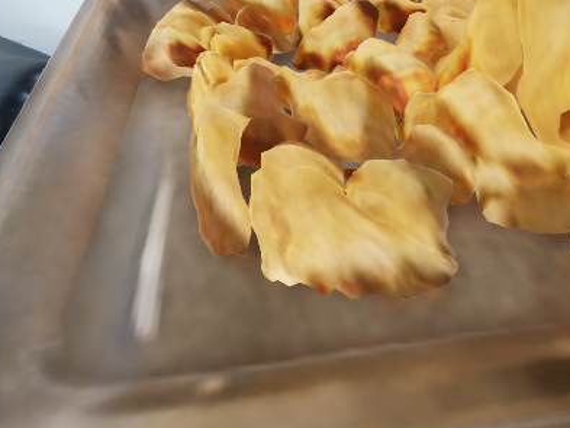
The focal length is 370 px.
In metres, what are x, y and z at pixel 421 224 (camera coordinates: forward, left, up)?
(0.102, -0.039, -0.002)

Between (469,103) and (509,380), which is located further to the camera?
(469,103)

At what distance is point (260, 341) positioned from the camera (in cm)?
9.2

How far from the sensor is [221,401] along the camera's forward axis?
0.250 feet

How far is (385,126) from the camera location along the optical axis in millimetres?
124

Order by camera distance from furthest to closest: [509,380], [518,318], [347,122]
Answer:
[347,122] → [518,318] → [509,380]

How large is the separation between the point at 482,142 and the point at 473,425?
0.083 m

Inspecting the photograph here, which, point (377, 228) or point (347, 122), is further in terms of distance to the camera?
point (347, 122)

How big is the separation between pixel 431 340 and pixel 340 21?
125 millimetres

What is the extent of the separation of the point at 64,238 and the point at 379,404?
0.087 meters

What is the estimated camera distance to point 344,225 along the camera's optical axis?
96mm

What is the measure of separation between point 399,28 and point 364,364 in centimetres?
15.9

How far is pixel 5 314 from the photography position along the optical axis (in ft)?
0.287

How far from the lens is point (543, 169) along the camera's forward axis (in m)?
0.107

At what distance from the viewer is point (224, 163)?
4.00 inches

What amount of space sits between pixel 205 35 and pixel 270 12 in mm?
43

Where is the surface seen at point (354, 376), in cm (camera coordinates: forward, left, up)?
(7.8, -1.5, -3.3)

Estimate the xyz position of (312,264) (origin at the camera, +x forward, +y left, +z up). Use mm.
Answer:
(98, -8, -13)

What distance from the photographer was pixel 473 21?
4.16 inches

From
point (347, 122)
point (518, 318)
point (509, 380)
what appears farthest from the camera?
point (347, 122)

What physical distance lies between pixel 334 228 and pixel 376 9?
0.108m

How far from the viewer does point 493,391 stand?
6.9 centimetres
